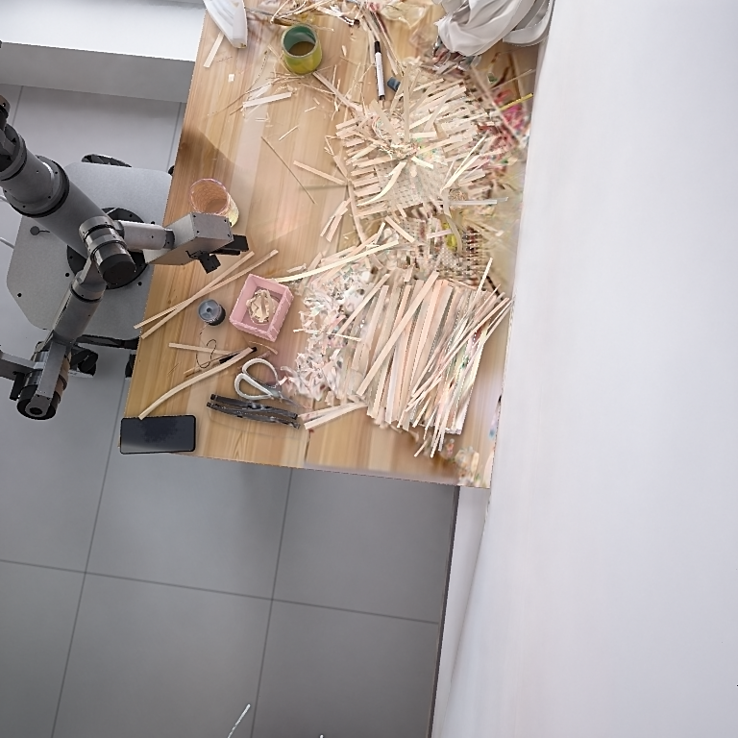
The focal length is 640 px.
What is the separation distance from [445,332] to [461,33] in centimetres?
66.1

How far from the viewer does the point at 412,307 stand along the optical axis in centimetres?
133.9

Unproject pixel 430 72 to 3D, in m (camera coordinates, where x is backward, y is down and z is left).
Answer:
(-1.460, -0.675, -0.141)

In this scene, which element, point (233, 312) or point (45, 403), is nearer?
point (45, 403)

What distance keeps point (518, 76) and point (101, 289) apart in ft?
3.363

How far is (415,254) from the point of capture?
1380mm

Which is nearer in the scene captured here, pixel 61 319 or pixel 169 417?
pixel 61 319

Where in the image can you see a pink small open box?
(242, 314)

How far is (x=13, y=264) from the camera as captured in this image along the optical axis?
1.879 m

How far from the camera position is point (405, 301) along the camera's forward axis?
4.427 ft

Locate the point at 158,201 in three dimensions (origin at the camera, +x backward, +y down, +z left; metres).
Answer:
(-1.897, -0.496, 0.624)

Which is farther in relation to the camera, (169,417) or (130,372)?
(130,372)

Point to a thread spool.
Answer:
(212,317)

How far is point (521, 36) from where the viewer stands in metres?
1.378

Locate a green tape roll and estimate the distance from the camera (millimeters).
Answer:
(299, 30), 1451 millimeters

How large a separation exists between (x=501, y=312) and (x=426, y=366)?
0.626 feet

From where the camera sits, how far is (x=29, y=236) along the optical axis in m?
1.894

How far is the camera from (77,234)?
162.4 centimetres

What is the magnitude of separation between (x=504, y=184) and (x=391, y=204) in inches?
9.88

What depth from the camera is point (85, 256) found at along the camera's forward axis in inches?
69.28
